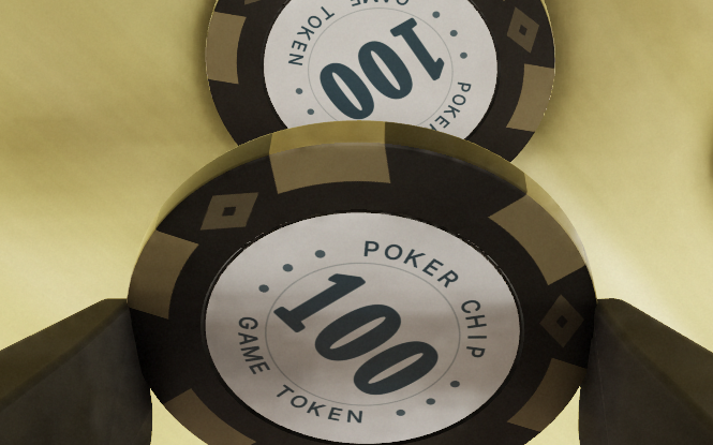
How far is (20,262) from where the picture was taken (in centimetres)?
14.9

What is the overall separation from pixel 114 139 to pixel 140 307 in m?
0.049

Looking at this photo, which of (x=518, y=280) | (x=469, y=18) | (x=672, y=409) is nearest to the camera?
(x=672, y=409)

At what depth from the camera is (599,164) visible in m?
0.136

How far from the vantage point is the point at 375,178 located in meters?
0.084

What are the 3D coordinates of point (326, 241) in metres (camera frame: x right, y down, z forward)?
(-0.002, 0.002, 0.088)

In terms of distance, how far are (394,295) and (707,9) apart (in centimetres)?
5.7

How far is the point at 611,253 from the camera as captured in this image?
0.474ft

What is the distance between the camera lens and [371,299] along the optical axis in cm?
9.1

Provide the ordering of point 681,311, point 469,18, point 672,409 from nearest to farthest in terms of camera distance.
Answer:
1. point 672,409
2. point 469,18
3. point 681,311

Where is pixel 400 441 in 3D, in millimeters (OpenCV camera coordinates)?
(4, 20, 102)

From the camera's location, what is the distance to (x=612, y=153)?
135 millimetres

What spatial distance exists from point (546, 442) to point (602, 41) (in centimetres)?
6.9

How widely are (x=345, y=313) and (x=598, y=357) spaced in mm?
21

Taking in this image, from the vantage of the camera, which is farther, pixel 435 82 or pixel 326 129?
pixel 435 82

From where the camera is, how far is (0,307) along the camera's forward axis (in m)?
0.155

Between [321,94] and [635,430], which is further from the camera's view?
[321,94]

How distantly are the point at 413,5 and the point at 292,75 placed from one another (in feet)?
0.054

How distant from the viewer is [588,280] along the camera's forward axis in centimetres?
8.9

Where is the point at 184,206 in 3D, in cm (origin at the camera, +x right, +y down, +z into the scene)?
(-1.3, -0.1, 8.6)

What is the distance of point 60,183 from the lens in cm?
14.1

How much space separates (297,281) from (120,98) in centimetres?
5.3

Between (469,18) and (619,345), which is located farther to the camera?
(469,18)
